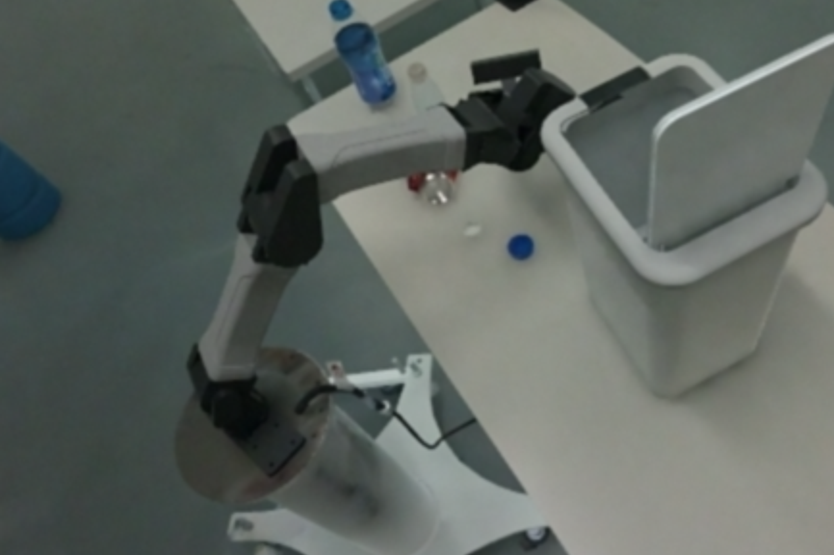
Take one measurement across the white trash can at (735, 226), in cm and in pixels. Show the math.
Real size ≈ 31.2 cm
Endpoints: (683, 54), (764, 320)
Apparent size = √((764 - 683)² + (320 - 54)²) = 278 px
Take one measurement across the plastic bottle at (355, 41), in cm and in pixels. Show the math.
Real size ≈ 20.5 cm
Endpoints: (335, 0), (388, 107)
Apparent size = √((388 - 335)² + (107 - 0)²) = 119 px
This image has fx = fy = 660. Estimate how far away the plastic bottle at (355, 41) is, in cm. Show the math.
Depth = focal length × real size / apparent size = 660 × 20.5 / 119 = 113.7 cm
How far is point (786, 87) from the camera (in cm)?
48.1
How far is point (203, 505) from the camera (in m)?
1.74
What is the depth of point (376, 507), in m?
1.21
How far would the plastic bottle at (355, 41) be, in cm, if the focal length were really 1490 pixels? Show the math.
Depth = focal length × real size / apparent size = 1490 × 20.5 / 119 = 256.7 cm
